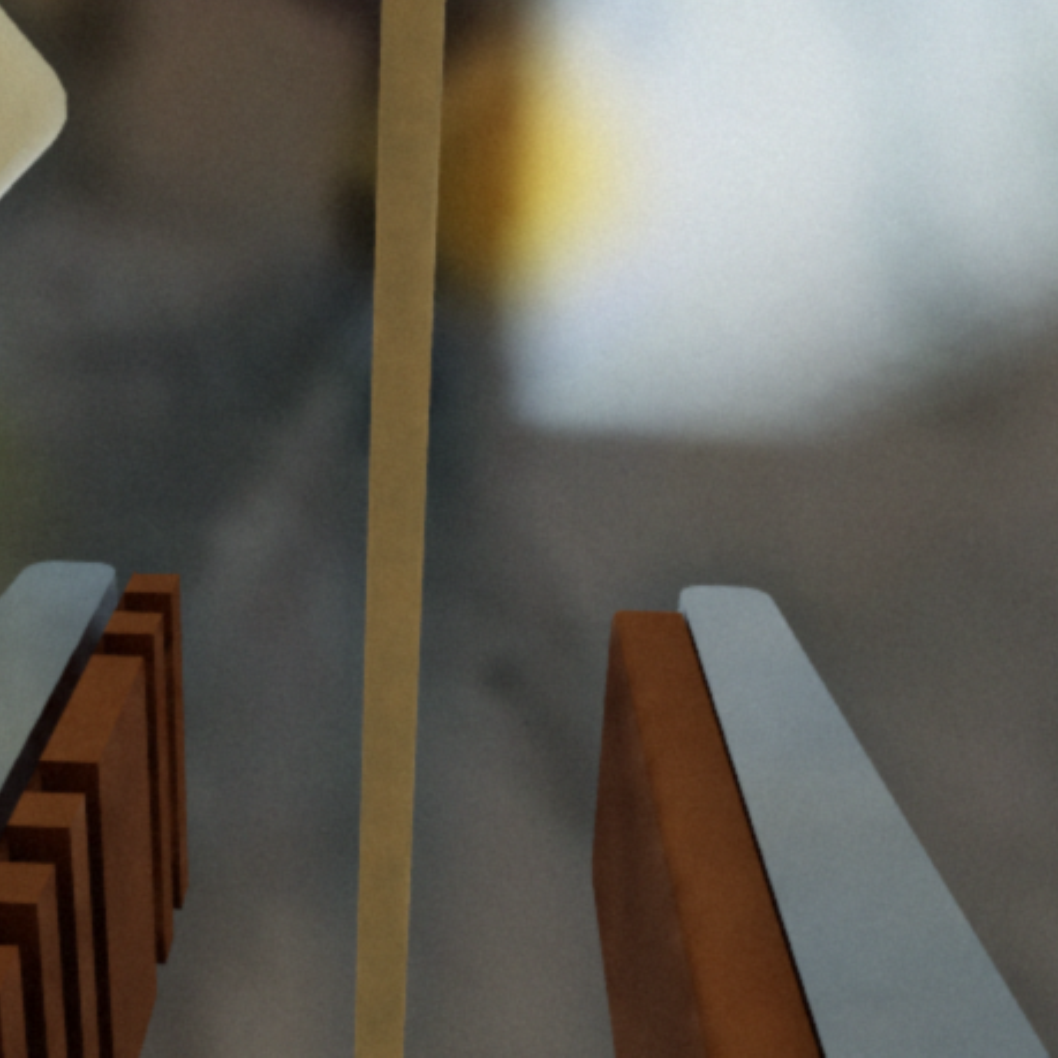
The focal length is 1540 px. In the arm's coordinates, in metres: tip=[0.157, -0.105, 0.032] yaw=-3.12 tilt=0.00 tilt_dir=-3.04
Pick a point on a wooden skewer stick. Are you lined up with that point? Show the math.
Wooden skewer stick: at (388, 641)
Spot straight below the gripper: (401, 636)
Gap right in the picture ≈ 0.000 m
Gap up in the picture ≈ 0.000 m
Picture right, in the arm's axes = (cos(yaw), sin(yaw)) = (cos(-3.12), sin(-3.12)) = (-1.000, -0.022)
Picture up, in the arm's axes = (-sin(yaw), cos(yaw)) = (0.022, -1.000)
Move = gap right · picture right + gap up · picture up = 0.000 · (-1.000, -0.022) + 0.000 · (0.022, -1.000) = (0.000, 0.000) m
New position = tip + move = (0.157, -0.105) + (0.000, 0.000) = (0.157, -0.105) m
Length of the move = √(0.000² + 0.000²) = 0.000 m
Lined up (within 0.02 m)? 0.000 < 0.02, so yes
